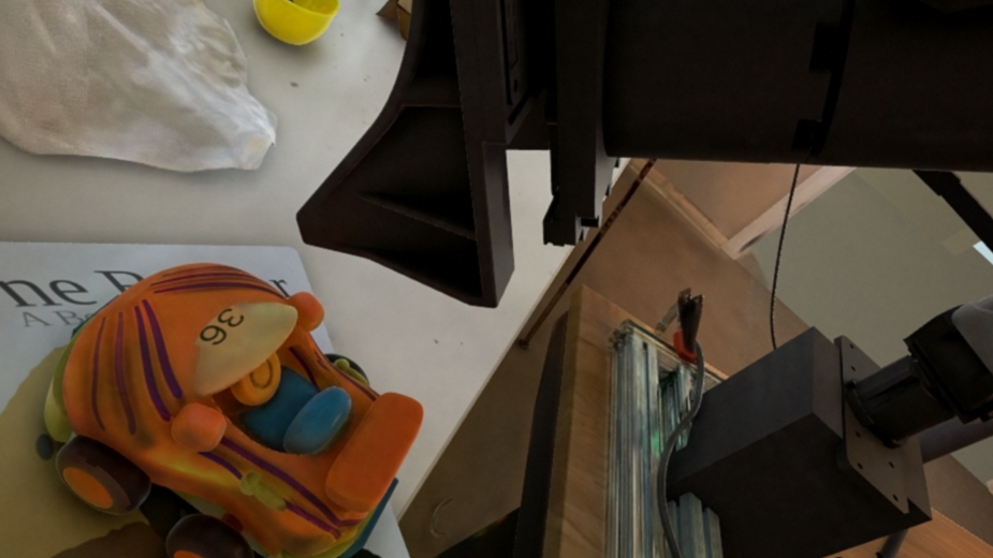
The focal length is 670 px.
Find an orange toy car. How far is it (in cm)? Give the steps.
Position in the image: (294, 451)
Opposite edges: (88, 318), (374, 526)
Span in the image = √((374 - 88)² + (526 - 318)²) = 354 px
Physical span ≈ 11.9 cm
Depth = focal length × physical span / span in the image = 670 × 11.9 / 354 = 22.5 cm
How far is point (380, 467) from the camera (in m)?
0.214
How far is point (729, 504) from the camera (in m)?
0.656
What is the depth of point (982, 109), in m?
0.152
